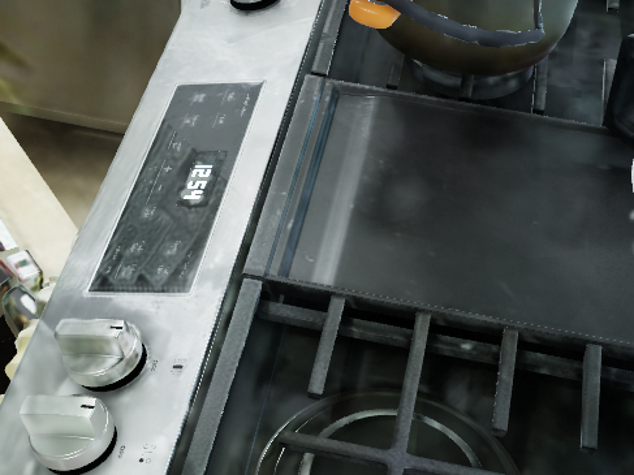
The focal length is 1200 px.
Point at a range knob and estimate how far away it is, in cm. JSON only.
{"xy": [67, 432], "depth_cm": 75.1}
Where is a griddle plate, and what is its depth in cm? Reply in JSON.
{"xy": [561, 208], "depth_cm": 90.6}
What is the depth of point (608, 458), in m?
0.810
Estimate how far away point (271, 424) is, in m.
0.814
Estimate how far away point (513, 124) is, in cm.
97.0
